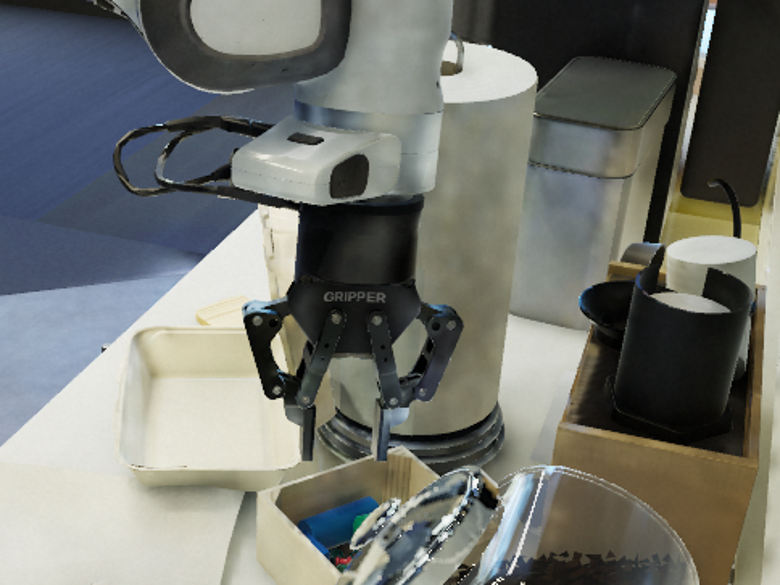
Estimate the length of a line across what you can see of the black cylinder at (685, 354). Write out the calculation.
Physical size ≈ 6.5 cm
Opposite edges: (622, 345), (736, 362)
Apparent size = √((736 - 622)² + (362 - 345)²) = 115 px
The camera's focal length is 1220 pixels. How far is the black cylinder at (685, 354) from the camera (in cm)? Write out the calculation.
Distance = focal length × physical size / apparent size = 1220 × 6.5 / 115 = 69.0 cm
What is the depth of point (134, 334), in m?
1.13
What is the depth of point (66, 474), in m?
0.98
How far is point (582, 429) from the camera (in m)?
0.72
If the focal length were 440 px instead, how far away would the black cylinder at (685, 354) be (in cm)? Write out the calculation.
Distance = focal length × physical size / apparent size = 440 × 6.5 / 115 = 24.9 cm
